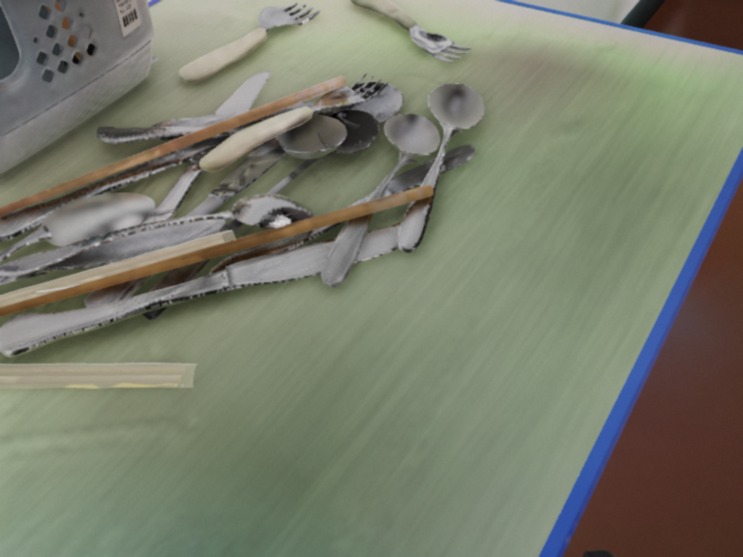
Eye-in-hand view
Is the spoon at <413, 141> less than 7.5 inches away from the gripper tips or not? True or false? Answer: False
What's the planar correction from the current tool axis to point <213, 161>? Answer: 3.1 inches left; 2.4 inches down
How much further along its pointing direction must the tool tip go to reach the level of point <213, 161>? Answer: 15.6 inches
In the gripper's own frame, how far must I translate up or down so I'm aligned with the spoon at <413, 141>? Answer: 2.5 inches down
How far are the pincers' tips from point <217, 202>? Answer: 15.7 inches
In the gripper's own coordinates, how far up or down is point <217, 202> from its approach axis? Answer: 3.2 inches down
